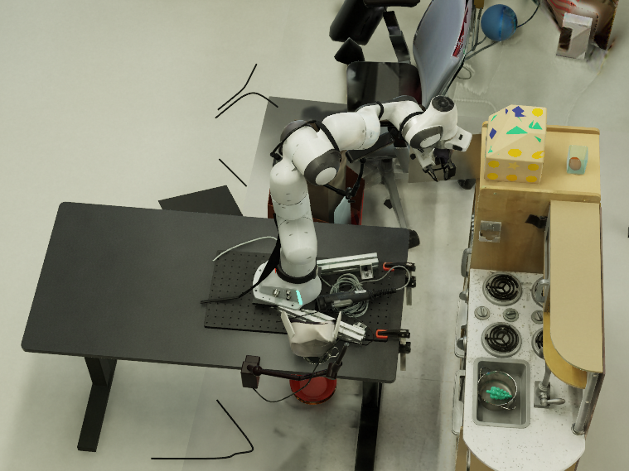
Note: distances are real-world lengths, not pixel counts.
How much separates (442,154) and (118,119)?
2.078 m

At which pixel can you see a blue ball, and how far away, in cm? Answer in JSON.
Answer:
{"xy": [498, 20], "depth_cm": 597.8}

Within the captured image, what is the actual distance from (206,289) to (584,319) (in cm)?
125.0

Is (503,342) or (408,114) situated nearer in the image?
(408,114)

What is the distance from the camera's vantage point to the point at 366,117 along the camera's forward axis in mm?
3952

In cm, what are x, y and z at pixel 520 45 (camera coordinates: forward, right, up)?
(608.6, 92.2, 84.8)

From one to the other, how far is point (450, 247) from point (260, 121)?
103.2 cm

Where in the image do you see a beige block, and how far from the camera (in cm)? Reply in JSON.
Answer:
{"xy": [505, 159], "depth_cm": 428.4}

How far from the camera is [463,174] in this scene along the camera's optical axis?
4.685 m

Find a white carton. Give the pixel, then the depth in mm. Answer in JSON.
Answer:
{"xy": [579, 37], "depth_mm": 5924}

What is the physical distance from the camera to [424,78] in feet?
16.622

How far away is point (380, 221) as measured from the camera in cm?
554.3

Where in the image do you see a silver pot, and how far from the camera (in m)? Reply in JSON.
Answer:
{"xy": [482, 386], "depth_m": 4.517}

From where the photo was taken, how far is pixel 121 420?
5042 millimetres

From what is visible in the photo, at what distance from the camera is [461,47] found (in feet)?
15.407

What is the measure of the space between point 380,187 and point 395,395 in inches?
38.47

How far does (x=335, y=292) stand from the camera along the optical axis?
4469mm

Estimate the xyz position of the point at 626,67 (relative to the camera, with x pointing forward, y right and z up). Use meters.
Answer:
(5.996, 1.375, 0.741)

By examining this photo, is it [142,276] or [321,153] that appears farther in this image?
[142,276]

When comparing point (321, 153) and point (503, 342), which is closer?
point (321, 153)

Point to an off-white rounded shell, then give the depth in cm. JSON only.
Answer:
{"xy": [306, 334], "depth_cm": 422.3}

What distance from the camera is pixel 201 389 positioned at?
201.21 inches
